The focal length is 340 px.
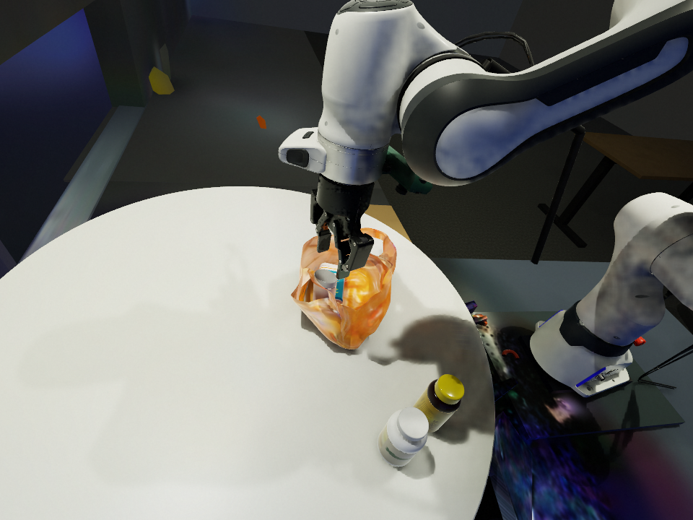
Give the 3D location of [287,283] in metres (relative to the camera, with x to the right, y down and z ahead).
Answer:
(-0.126, 0.049, 0.724)

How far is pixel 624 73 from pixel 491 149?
0.113 m

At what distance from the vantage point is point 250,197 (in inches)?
36.17

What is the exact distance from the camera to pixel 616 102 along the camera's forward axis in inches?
11.61

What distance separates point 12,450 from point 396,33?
67.5cm

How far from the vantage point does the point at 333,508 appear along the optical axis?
45.7 centimetres

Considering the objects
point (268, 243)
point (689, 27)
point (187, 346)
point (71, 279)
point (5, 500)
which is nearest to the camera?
point (689, 27)

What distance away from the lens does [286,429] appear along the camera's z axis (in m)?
0.517

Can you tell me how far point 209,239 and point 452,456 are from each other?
64.0 cm

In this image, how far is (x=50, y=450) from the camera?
445mm

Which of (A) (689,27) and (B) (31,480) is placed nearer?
(A) (689,27)

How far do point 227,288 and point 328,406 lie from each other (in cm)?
30.8

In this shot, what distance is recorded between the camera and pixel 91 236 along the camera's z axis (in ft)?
2.370

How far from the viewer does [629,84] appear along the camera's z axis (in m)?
0.287

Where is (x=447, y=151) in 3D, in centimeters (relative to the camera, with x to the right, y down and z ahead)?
(8.5, -9.3, 29.5)

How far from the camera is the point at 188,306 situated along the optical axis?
0.640 metres

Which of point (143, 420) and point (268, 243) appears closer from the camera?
point (143, 420)
